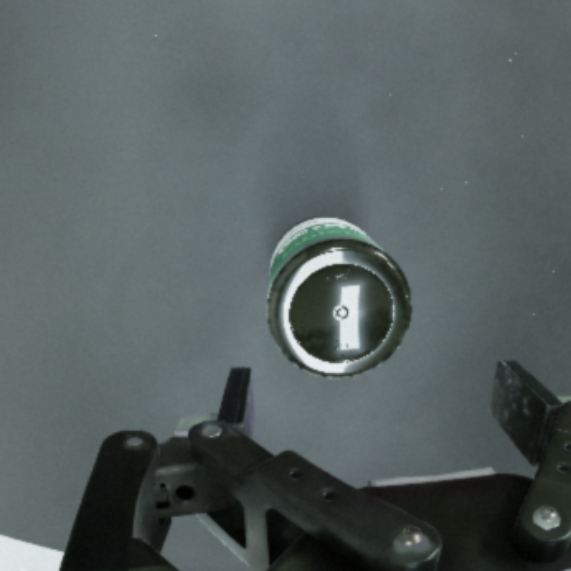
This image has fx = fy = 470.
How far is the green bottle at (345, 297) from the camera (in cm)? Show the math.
Physical size ≈ 6.1 cm
Edges: (267, 297), (410, 297)
Size in pixels = 410 − 267 = 143 px
Depth = focal length × physical size / size in pixels = 470 × 6.1 / 143 = 20.0 cm
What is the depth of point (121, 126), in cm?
28.5
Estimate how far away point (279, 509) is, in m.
0.081
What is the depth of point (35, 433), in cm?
34.1
